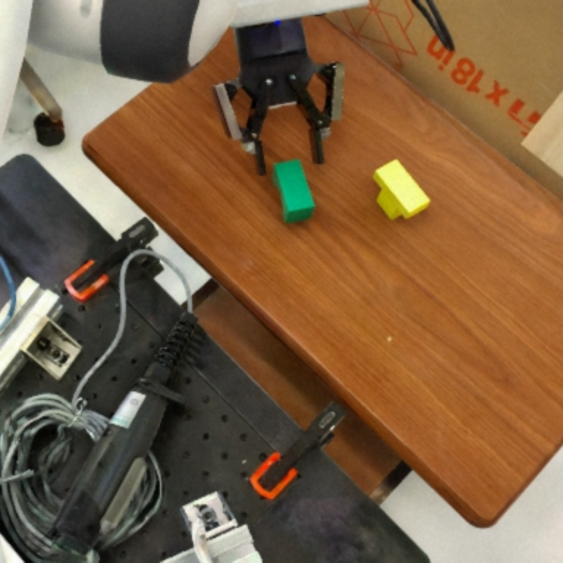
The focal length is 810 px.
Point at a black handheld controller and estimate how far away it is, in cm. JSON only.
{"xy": [122, 440], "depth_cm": 71.3}
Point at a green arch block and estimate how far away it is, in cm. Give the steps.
Location: (293, 176)
Edges: (283, 162), (301, 220)
Apparent size = sqrt((301 - 283)**2 + (220 - 162)**2) = 61 px
Physical size ~ 6.6 cm
Depth = focal length * physical size / apparent size = 810 * 6.6 / 61 = 87.6 cm
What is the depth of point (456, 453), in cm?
79.6
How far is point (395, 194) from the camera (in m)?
0.857
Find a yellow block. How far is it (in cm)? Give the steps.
Location: (393, 184)
Edges: (382, 165), (419, 211)
Apparent size = sqrt((419 - 382)**2 + (211 - 165)**2) = 59 px
Physical size ~ 6.3 cm
Depth = focal length * physical size / apparent size = 810 * 6.3 / 59 = 86.5 cm
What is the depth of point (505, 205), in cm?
90.4
